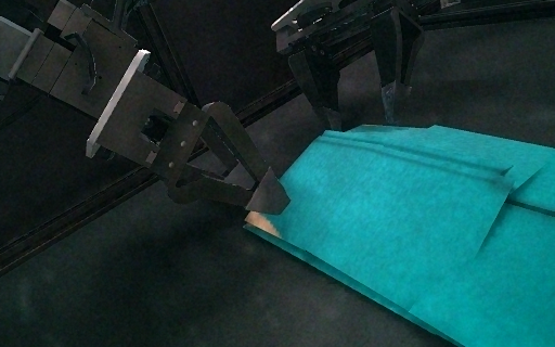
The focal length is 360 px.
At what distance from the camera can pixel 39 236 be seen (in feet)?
1.08

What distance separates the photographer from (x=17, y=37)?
17.5cm

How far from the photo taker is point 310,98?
320mm

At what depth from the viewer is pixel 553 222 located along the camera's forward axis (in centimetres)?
16.0

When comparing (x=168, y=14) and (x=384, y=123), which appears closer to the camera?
(x=384, y=123)

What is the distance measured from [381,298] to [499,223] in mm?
67

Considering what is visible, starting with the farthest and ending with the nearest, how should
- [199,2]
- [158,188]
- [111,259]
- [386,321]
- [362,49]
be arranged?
[362,49] > [199,2] > [158,188] > [111,259] > [386,321]

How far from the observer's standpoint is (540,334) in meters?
0.13

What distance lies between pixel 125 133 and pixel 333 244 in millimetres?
123

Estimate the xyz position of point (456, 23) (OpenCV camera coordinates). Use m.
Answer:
(0.279, -0.233, 0.552)

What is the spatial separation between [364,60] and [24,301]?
0.51m

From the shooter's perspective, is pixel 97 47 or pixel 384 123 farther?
pixel 384 123

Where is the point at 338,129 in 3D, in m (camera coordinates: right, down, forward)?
(0.056, -0.040, 0.324)

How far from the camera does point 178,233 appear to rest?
0.29 m

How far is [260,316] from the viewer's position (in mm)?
193

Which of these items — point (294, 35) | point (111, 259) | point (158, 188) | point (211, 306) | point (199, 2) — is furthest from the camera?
point (199, 2)

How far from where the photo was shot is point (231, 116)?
0.601 feet

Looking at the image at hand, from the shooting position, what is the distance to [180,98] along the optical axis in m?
0.15

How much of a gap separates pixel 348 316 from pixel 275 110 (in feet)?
1.11

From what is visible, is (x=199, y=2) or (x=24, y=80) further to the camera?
(x=199, y=2)

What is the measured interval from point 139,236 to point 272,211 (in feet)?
0.48

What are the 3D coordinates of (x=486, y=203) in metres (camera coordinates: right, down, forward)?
(0.100, 0.014, 0.170)

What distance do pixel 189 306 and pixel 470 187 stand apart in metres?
0.17
